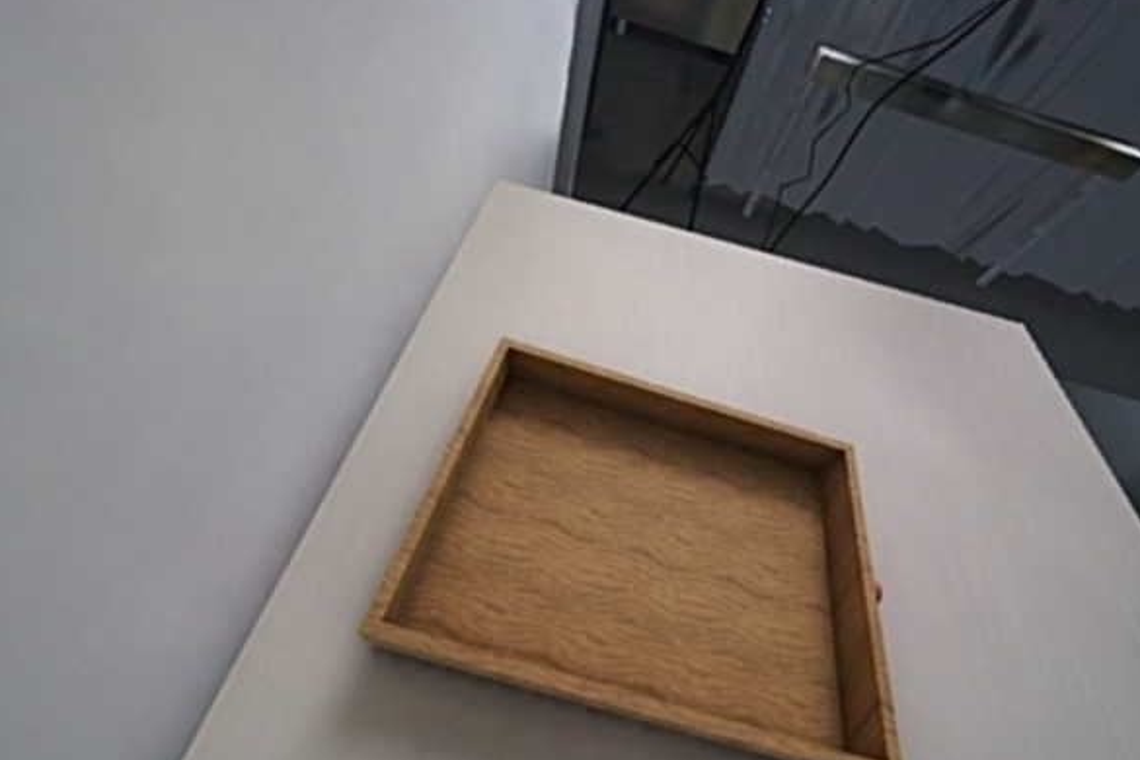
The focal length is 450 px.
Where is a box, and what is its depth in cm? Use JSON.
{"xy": [684, 523], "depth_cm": 32.5}
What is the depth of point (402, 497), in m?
0.299
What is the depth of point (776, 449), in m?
0.366
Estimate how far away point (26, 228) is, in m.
0.107
